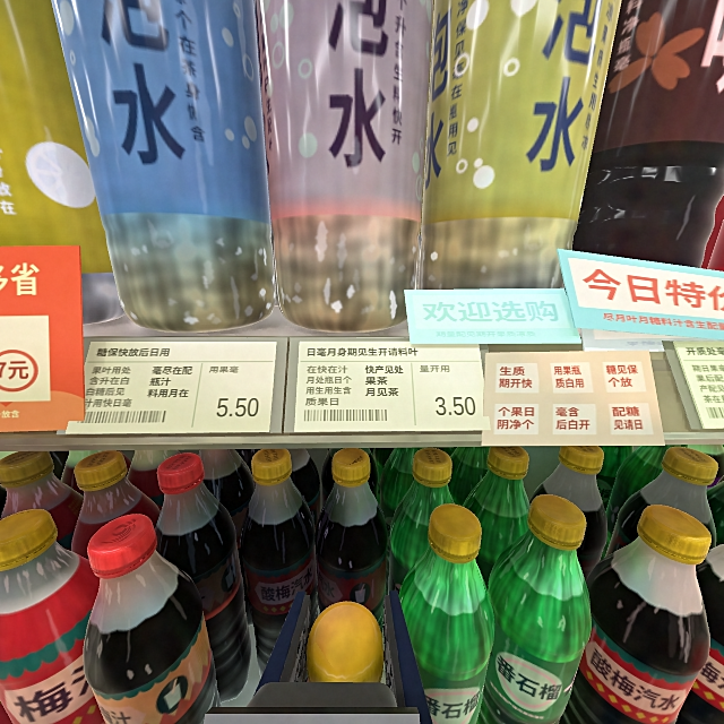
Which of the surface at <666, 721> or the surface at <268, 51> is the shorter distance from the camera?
surface at <268, 51>

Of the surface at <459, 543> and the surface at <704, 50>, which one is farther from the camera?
surface at <459, 543>

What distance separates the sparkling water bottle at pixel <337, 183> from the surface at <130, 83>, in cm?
6.5

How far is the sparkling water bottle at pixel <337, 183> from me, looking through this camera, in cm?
10.2

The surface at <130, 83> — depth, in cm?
9.2

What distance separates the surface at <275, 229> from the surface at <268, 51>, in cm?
5.2

